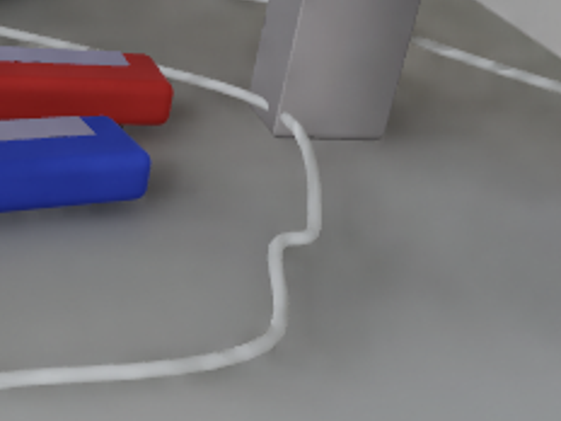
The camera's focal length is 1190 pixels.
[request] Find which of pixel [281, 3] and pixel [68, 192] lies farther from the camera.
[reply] pixel [281, 3]
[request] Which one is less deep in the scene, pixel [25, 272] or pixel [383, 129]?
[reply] pixel [25, 272]
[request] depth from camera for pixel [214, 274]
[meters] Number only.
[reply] 0.302
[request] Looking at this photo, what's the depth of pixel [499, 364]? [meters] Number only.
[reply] 0.292
